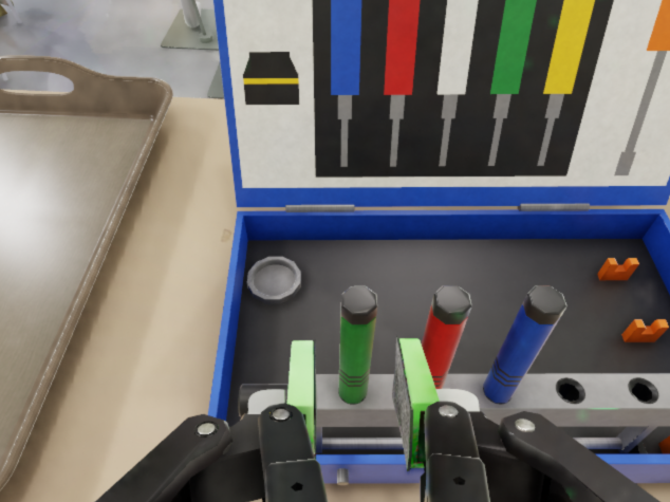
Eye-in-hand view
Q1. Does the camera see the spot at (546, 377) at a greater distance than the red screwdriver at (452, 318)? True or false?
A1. True.

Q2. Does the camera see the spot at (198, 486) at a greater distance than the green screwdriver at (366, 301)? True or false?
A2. False.

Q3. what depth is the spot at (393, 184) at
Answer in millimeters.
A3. 374mm.

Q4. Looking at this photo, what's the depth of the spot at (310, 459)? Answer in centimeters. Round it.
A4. 12cm.

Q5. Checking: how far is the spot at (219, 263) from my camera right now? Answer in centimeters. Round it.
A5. 40cm.

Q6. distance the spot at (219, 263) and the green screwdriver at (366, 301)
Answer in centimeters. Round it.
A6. 23cm.

